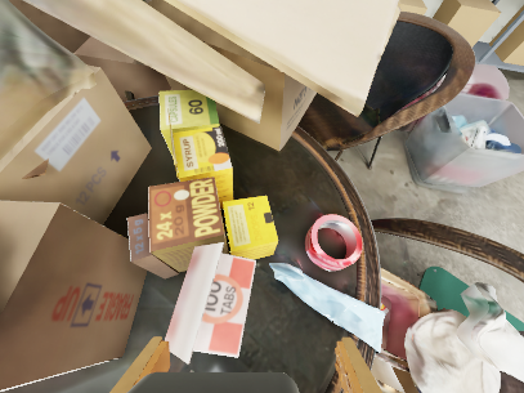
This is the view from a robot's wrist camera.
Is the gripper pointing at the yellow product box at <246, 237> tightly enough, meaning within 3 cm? Nope
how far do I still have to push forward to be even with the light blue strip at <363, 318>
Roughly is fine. 27 cm
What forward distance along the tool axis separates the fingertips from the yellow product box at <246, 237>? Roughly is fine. 27 cm
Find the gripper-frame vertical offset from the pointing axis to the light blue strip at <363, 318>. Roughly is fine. Down: 18 cm
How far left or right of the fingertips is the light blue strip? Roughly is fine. Right: 17 cm
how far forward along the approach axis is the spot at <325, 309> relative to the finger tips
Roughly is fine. 27 cm
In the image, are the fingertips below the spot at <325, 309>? Yep
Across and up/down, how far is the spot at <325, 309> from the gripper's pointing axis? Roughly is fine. Right: 10 cm and down: 17 cm
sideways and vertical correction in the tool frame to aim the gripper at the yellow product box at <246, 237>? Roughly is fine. Left: 3 cm and down: 4 cm
